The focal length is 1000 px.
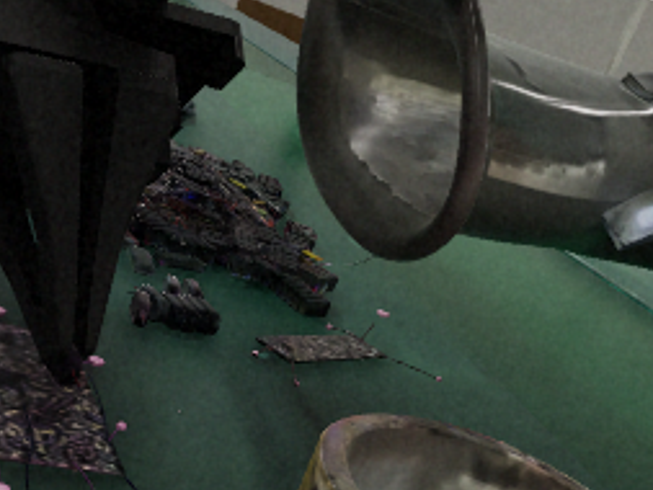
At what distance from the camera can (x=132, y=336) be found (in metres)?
0.40

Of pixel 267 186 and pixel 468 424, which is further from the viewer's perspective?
pixel 267 186

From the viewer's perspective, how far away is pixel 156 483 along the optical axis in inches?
11.42

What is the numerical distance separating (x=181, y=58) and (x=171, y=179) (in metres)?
0.26

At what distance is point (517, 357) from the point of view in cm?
60.2

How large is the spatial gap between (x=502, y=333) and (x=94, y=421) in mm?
384

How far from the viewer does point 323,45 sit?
0.39 meters

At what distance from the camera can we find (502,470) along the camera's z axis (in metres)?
0.25

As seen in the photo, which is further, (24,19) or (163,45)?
(163,45)

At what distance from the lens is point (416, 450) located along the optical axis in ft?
0.82

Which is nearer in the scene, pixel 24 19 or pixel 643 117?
pixel 24 19

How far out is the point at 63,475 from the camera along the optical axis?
0.901ft

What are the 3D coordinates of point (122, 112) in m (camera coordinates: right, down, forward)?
(-0.056, -0.036, 0.279)

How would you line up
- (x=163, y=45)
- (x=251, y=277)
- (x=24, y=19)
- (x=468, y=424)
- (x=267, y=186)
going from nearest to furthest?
(x=24, y=19), (x=163, y=45), (x=468, y=424), (x=251, y=277), (x=267, y=186)

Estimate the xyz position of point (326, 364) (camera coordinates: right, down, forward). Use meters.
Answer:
(0.000, 0.054, 0.450)

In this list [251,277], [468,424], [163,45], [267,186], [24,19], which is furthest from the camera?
[267,186]

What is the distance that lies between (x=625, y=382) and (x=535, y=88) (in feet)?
1.36

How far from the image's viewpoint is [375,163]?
349 mm

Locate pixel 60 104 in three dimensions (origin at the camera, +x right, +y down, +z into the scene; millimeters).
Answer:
(-70, -37, 269)

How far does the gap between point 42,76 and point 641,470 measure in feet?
1.15

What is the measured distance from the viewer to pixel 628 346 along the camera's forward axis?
761mm

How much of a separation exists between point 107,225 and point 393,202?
88 mm

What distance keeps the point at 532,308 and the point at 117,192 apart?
534 millimetres
